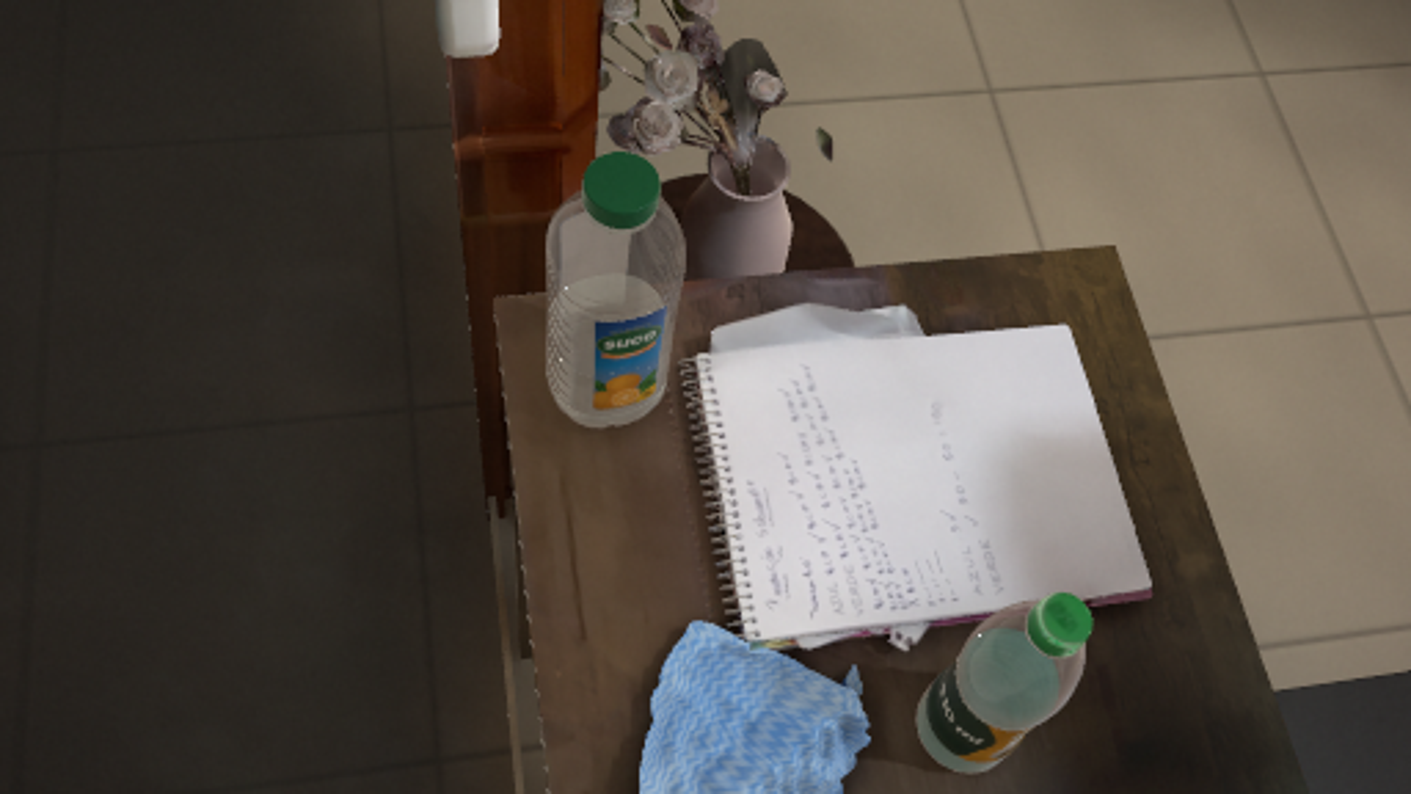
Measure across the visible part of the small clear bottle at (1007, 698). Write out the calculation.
Actual size ≈ 5.6 cm
Edge pixels: (962, 653), (1036, 727)
Size in pixels = √((1036 - 962)² + (727 - 653)²) = 105 px
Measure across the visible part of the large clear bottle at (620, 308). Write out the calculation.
Actual size ≈ 8.2 cm
Edge pixels: (545, 308), (677, 308)
Size in pixels = 677 - 545 = 132 px
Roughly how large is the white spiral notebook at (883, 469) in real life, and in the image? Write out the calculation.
Actual size ≈ 28.2 cm
Edge pixels: (709, 507), (1099, 424)
Size in pixels = √((1099 - 709)² + (507 - 424)²) = 399 px
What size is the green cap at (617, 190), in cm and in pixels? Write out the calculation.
Actual size ≈ 4.3 cm
Edge pixels: (582, 190), (660, 190)
Size in pixels = 660 - 582 = 78 px
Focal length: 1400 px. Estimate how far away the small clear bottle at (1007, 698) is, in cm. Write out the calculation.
Depth = focal length × actual size / size in pixels = 1400 × 5.6 / 105 = 74.7 cm
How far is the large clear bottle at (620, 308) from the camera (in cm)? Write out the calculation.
Depth = focal length × actual size / size in pixels = 1400 × 8.2 / 132 = 87.0 cm
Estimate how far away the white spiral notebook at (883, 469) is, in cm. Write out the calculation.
Depth = focal length × actual size / size in pixels = 1400 × 28.2 / 399 = 98.9 cm
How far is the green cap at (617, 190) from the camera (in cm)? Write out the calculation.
Depth = focal length × actual size / size in pixels = 1400 × 4.3 / 78 = 77.2 cm
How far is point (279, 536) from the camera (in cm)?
168.4
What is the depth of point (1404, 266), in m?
2.055
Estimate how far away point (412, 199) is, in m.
1.932
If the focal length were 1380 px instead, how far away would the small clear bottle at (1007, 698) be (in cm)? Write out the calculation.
Depth = focal length × actual size / size in pixels = 1380 × 5.6 / 105 = 73.6 cm
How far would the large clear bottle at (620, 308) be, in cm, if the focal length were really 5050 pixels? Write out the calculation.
Depth = focal length × actual size / size in pixels = 5050 × 8.2 / 132 = 313.7 cm
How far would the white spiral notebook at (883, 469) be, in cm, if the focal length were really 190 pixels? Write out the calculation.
Depth = focal length × actual size / size in pixels = 190 × 28.2 / 399 = 13.4 cm
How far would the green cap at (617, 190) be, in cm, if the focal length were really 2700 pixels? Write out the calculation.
Depth = focal length × actual size / size in pixels = 2700 × 4.3 / 78 = 148.8 cm
